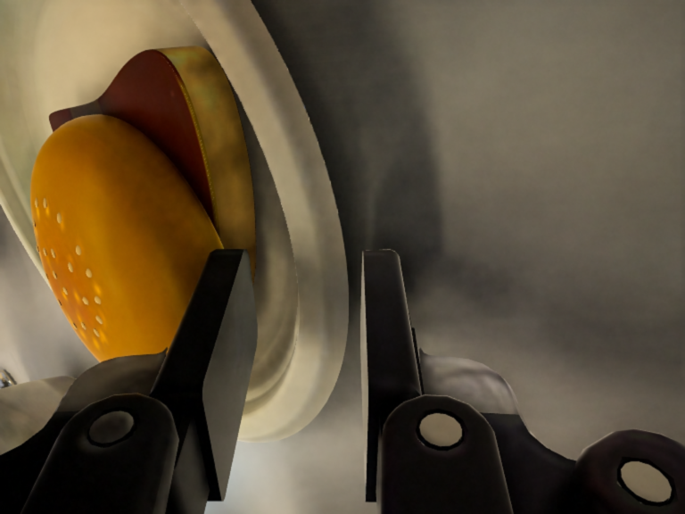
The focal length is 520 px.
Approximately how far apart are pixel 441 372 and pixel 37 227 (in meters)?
0.105

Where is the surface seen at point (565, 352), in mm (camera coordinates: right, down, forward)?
(37, 16, 86)

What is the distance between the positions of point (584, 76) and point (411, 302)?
51 mm

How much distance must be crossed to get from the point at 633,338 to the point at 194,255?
77 millimetres

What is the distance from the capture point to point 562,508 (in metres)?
0.052

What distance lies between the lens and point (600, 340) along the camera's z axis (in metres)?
0.081

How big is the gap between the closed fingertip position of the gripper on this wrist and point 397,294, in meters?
0.025

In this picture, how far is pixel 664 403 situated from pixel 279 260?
0.257 ft

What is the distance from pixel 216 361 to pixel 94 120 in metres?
0.070

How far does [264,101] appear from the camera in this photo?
0.080 metres

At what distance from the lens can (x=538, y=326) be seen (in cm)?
8.7

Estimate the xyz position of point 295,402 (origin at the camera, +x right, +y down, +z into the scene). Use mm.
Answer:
(-10, 32, 115)

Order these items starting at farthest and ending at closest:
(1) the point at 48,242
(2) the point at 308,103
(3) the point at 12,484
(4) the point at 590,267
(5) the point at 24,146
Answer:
1. (5) the point at 24,146
2. (1) the point at 48,242
3. (2) the point at 308,103
4. (4) the point at 590,267
5. (3) the point at 12,484

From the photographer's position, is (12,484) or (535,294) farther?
(535,294)

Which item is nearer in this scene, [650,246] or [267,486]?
[650,246]

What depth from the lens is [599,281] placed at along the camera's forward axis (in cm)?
7.7

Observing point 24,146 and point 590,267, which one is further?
point 24,146

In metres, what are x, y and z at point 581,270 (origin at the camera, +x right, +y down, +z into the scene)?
(0.036, 0.002, 0.078)

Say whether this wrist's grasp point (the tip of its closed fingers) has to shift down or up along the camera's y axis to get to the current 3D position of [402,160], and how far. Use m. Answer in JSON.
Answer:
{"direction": "up", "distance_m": 0.024}

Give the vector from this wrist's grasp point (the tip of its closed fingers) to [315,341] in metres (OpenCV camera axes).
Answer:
(0.002, 0.010, 0.001)

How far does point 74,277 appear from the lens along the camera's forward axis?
0.117m

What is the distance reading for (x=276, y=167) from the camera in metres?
0.085

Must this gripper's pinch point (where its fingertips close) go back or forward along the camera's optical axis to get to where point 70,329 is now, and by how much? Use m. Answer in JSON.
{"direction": "forward", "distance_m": 0.143}

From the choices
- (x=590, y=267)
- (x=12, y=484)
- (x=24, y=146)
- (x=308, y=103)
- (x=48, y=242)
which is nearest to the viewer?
(x=12, y=484)

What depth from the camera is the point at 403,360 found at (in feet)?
0.218

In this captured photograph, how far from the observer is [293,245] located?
91 mm
